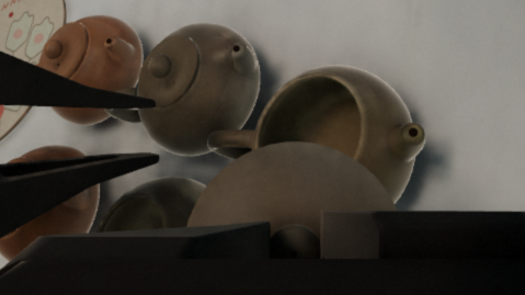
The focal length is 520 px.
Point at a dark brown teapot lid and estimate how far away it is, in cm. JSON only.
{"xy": [160, 69], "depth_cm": 28.3}
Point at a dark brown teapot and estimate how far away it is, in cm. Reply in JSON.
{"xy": [224, 72], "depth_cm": 28.5}
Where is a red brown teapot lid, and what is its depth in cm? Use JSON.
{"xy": [55, 60], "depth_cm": 35.3}
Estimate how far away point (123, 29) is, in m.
0.363
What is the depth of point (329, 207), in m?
0.135
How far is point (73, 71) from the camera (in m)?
0.342
